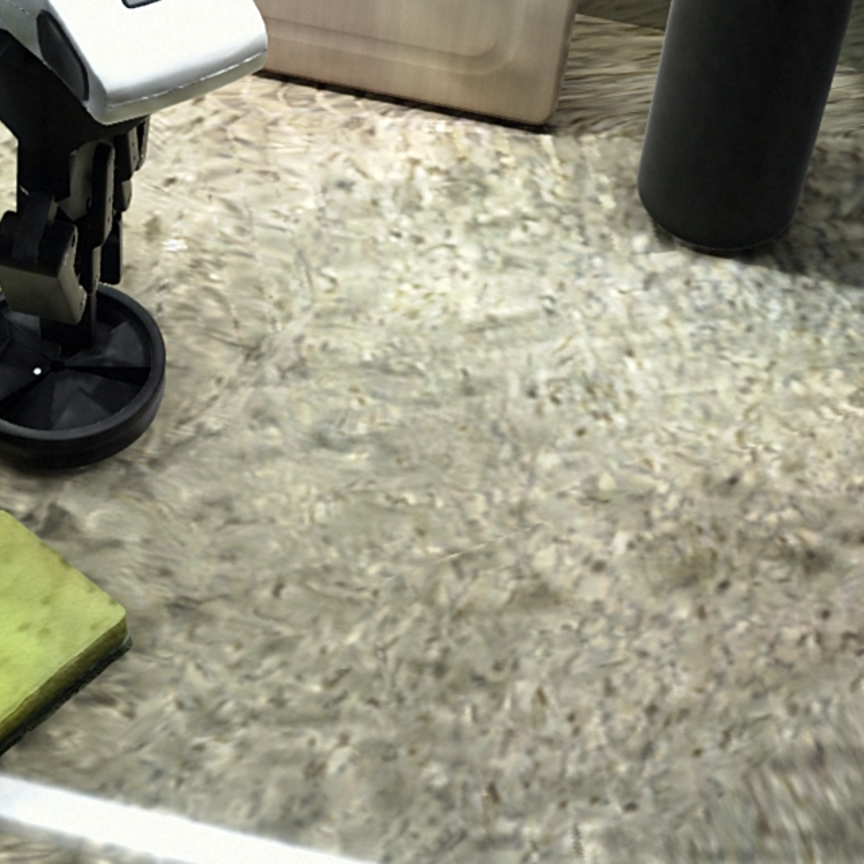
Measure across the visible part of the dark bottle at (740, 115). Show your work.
True size: about 6.9 cm
Endpoints: (652, 98), (817, 131)
Size in pixels = sqrt((817 - 652)^2 + (131 - 98)^2) = 168 px
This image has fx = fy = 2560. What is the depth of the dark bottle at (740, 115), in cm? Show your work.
Depth = focal length * true size / size in pixels = 2560 * 6.9 / 168 = 105.1 cm
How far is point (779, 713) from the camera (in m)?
0.943
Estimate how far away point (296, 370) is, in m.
1.037
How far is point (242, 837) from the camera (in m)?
0.903
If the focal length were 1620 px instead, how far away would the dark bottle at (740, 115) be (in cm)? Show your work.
Depth = focal length * true size / size in pixels = 1620 * 6.9 / 168 = 66.5 cm
